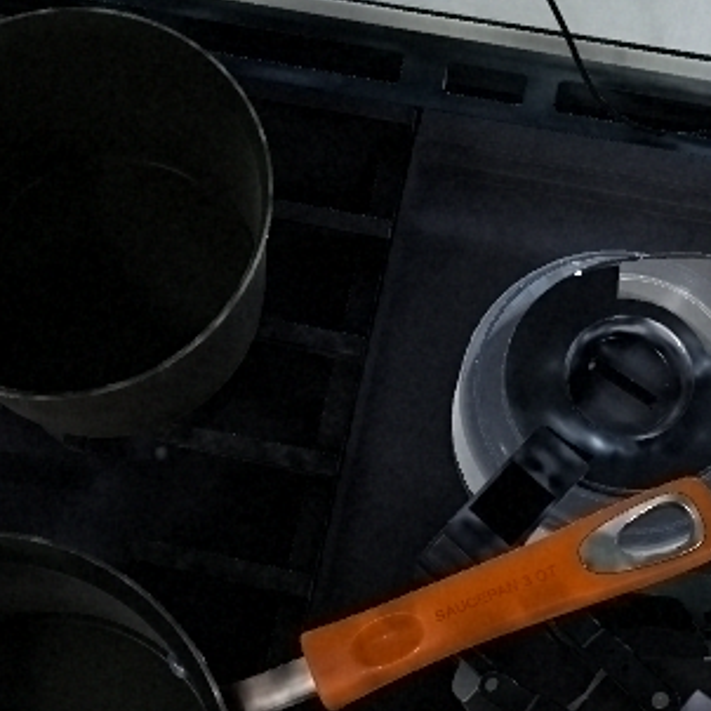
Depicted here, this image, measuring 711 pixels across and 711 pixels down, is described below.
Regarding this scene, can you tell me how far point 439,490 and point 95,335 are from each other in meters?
0.178

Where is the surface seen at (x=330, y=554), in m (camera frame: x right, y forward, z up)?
(-0.011, 0.574, -0.090)

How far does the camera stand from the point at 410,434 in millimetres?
594

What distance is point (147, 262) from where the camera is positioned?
613 millimetres

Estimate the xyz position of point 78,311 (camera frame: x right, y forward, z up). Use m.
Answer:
(-0.132, 0.606, 0.021)

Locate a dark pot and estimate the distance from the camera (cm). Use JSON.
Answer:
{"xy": [78, 182], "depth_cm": 62.6}

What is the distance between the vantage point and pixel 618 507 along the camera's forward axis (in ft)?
1.343

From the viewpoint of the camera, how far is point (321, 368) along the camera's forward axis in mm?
670

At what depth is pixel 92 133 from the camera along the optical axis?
2.004 ft

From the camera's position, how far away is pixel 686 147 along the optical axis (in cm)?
63.3

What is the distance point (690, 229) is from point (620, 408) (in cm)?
15.3

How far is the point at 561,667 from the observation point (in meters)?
0.561

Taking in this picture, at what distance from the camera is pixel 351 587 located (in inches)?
22.53
